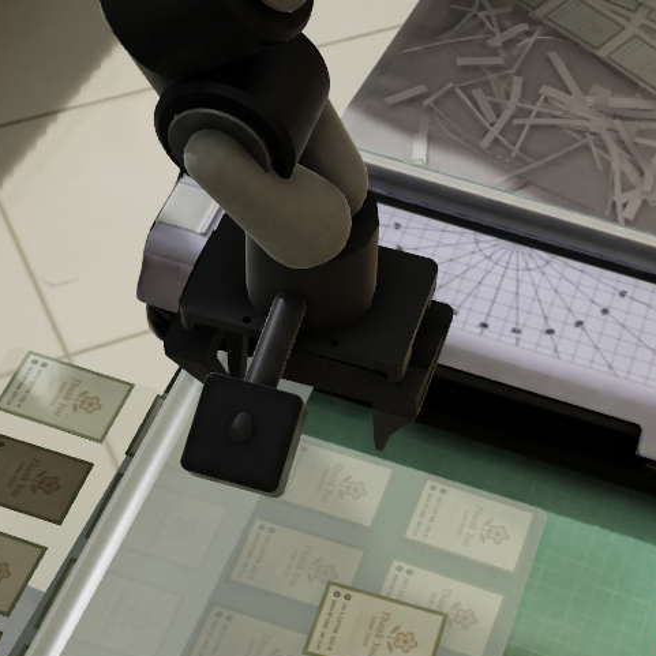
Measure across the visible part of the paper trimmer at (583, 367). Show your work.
Physical span ≈ 14.0 cm
Endpoints: (562, 467), (615, 222)
Span in pixels = √((615 - 562)² + (467 - 222)²) = 251 px
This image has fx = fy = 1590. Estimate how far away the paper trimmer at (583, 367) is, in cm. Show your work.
Distance = focal length · physical span / span in pixels = 1590 · 14.0 / 251 = 88.7 cm
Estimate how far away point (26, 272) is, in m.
2.179
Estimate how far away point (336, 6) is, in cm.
256.5
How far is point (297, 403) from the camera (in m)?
0.644
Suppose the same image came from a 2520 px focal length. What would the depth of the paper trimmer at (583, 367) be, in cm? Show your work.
Distance = focal length · physical span / span in pixels = 2520 · 14.0 / 251 = 140.6 cm
